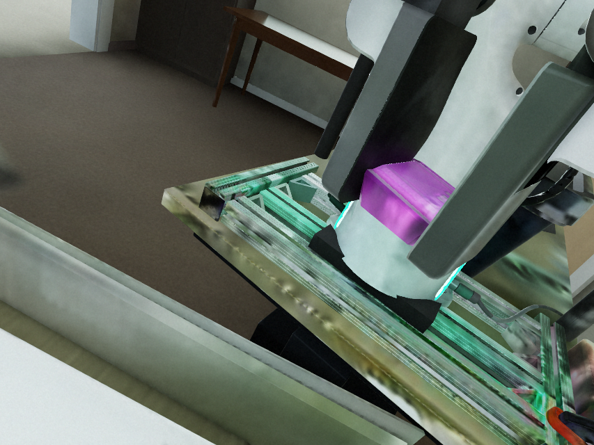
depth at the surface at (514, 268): 78.2 cm
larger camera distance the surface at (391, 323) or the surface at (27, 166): the surface at (27, 166)
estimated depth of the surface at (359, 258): 44.1 cm
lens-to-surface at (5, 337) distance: 22.2 cm
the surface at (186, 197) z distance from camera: 53.3 cm
